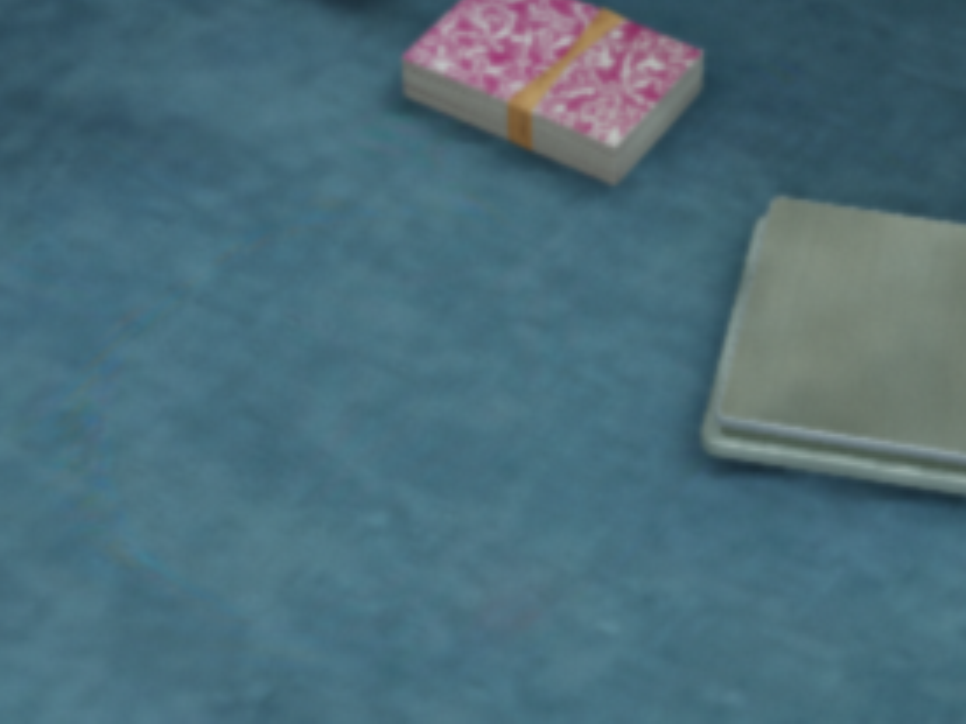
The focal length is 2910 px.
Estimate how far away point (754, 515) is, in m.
0.890
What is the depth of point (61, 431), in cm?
89.6
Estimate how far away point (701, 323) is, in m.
0.948
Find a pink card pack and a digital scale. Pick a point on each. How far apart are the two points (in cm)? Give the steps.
Pink card pack: pixel (621, 75), depth ≈ 100.4 cm
Digital scale: pixel (950, 341), depth ≈ 92.2 cm
Gap across the image ≈ 14.3 cm
Depth gap = 100.4 - 92.2 = 8.2 cm
Straight-line distance = sqrt(gap across the image^2 + depth gap^2) = sqrt(14.3^2 + 8.2^2) = 16.5 cm
